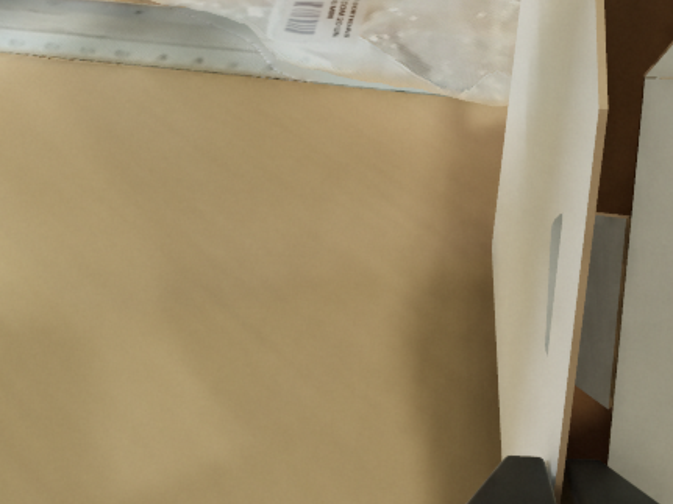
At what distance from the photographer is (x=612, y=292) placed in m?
0.098

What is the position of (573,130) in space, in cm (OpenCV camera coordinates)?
(2.2, -1.1, 9.2)

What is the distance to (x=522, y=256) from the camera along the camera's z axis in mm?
154

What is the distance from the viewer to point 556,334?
0.099m

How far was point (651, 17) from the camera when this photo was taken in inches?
7.78

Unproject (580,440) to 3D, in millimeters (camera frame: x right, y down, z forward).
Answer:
(44, 34, 180)

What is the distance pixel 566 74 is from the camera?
0.337 ft

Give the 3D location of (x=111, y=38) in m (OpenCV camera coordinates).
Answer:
(-0.064, -0.061, 0.296)

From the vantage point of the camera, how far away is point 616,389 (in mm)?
103

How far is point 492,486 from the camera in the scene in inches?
3.69

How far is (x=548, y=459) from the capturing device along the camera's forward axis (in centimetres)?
10.2

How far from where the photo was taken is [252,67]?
287mm
